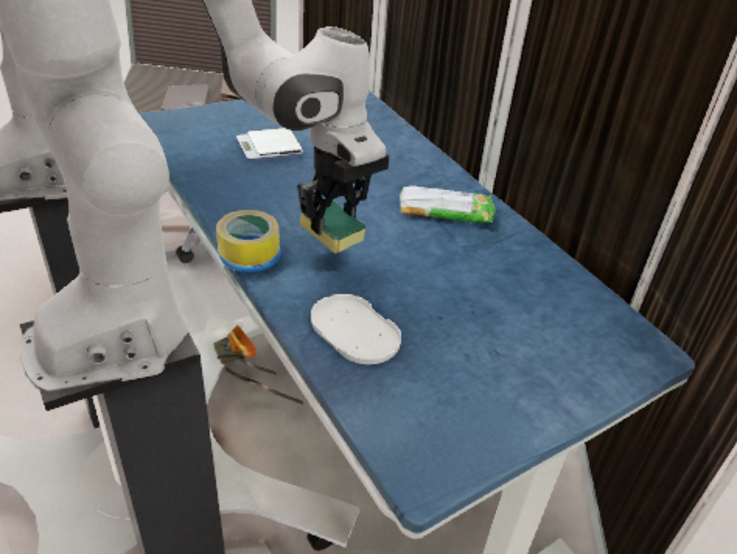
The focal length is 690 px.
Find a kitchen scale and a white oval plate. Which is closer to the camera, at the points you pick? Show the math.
Kitchen scale: at (266, 145), depth ≈ 152.1 cm
White oval plate: at (350, 336), depth ≈ 112.5 cm
Compare the depths: 112.5 < 152.1
Closer to the camera: white oval plate
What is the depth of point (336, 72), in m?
1.001
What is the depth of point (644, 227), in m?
1.501
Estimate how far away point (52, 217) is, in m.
1.317
